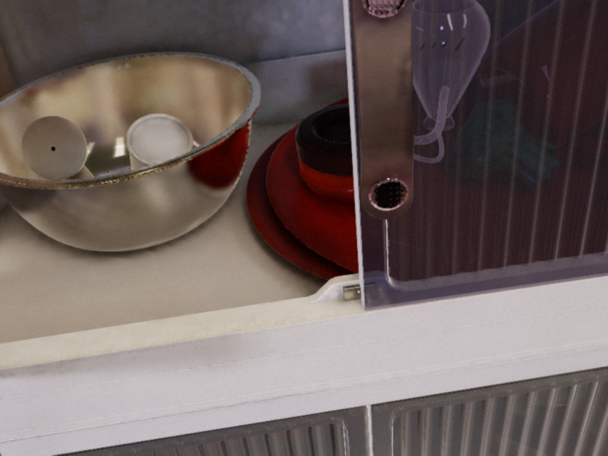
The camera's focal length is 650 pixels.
Please give distance of the surface at (290, 378) from the surface at (274, 65). Answer: They're about 28.0 centimetres apart.
Please give distance of the surface at (63, 431) from the surface at (227, 65). Answer: They're about 25.8 centimetres apart.
Please give distance of the surface at (302, 344) from the surface at (171, 112). Answer: They're about 25.9 centimetres apart.
State how much farther from the camera the surface at (171, 112) is than the surface at (290, 378). Answer: Something like 18.3 centimetres.
What's the camera depth reading for the surface at (63, 431)? Answer: Estimated at 30.7 centimetres.
Please compare the surface at (106, 232) and the surface at (274, 65) and say which is nearer to the camera. Answer: The surface at (106, 232) is the nearer one.
How far is the surface at (302, 344) from me, looking through this camera? Answer: That's 29.6 centimetres.
Can you tell how far the surface at (227, 65) is from the camera? Answer: The surface at (227, 65) sits about 44.7 centimetres away.
